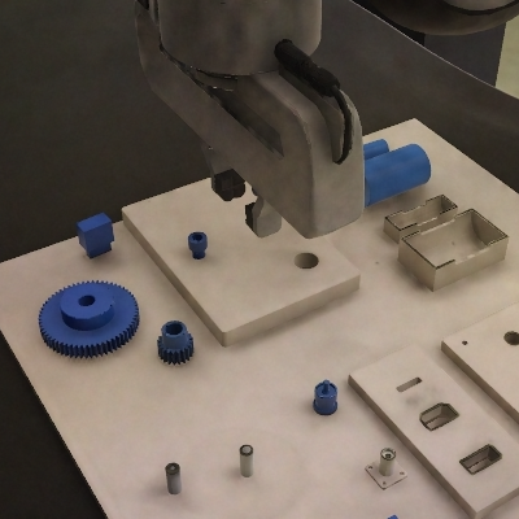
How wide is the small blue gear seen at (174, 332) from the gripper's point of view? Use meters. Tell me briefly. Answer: Something like 0.022 m.
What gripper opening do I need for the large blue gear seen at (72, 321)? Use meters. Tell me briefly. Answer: 0.062 m wide.
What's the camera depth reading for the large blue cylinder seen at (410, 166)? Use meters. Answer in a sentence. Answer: The depth is 0.694 m.
